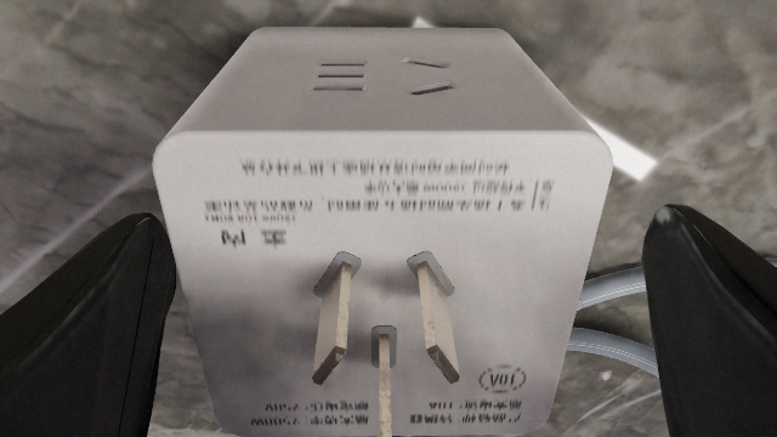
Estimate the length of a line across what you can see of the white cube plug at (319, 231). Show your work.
True size: about 5.9 cm
Edge pixels: (167, 231), (597, 231)
Apparent size = 597 - 167 = 430 px
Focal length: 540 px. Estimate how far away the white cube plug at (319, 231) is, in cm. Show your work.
Depth = focal length * true size / apparent size = 540 * 5.9 / 430 = 7.4 cm
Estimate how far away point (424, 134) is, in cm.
6.7
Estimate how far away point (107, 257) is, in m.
0.075
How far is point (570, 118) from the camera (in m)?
0.071
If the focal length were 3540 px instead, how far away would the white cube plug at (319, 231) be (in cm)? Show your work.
Depth = focal length * true size / apparent size = 3540 * 5.9 / 430 = 48.6 cm
